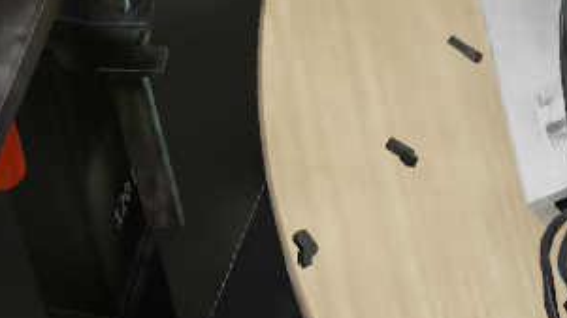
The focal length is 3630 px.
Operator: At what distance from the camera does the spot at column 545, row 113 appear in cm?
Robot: 134 cm
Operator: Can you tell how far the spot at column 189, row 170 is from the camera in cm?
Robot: 253 cm
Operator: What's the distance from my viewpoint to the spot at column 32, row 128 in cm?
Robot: 189 cm
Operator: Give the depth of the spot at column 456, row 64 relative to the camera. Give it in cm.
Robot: 162 cm
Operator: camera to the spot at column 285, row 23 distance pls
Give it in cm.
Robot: 165 cm
